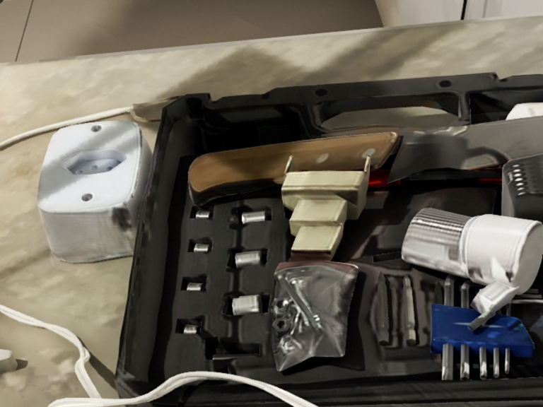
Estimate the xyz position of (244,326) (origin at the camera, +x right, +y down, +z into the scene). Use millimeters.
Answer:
(-15, 70, 558)

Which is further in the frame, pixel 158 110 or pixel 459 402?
pixel 158 110

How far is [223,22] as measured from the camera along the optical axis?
7.767 feet

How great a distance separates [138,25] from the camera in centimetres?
239.3

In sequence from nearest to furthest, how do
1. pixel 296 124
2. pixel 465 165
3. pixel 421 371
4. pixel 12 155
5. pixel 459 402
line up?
pixel 459 402
pixel 421 371
pixel 465 165
pixel 296 124
pixel 12 155

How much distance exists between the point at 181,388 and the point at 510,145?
0.852 feet

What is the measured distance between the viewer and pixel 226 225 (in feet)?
2.03

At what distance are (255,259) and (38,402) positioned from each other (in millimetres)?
150

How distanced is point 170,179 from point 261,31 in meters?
1.72

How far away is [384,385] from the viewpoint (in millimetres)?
487

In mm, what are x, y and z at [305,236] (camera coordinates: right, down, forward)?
(20, 19, 581)

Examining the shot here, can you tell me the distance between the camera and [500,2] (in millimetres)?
1297

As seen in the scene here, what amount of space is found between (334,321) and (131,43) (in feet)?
6.21

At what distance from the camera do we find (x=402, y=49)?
76.9 cm

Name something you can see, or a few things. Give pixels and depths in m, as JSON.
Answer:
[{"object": "white cylinder", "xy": [481, 258], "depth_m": 0.529}, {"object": "steel socket", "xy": [244, 261], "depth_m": 0.594}, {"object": "white cable", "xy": [82, 401], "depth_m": 0.474}, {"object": "beige plug adapter", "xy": [330, 198], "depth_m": 0.584}]

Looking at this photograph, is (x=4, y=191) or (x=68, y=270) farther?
(x=4, y=191)

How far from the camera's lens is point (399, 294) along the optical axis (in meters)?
0.56

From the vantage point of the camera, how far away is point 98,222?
60.6 cm
